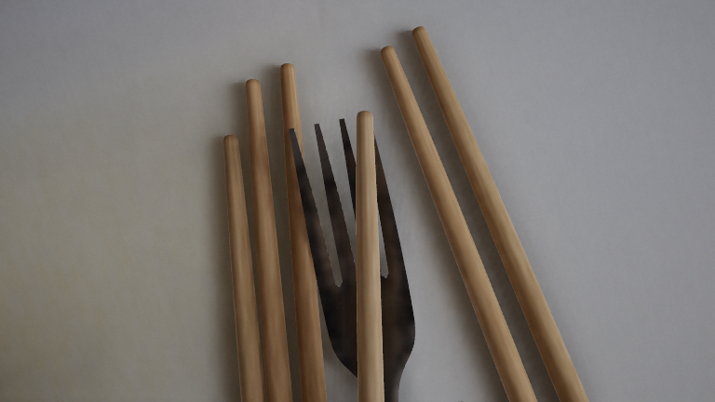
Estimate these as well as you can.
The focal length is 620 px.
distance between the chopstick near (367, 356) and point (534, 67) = 8.2cm.
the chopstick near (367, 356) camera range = 14.4cm.
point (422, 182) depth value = 15.8cm.
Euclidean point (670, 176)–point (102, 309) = 15.0cm.
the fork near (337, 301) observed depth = 15.9cm.
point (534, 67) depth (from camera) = 15.6cm.
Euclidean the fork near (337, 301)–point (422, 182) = 3.7cm.
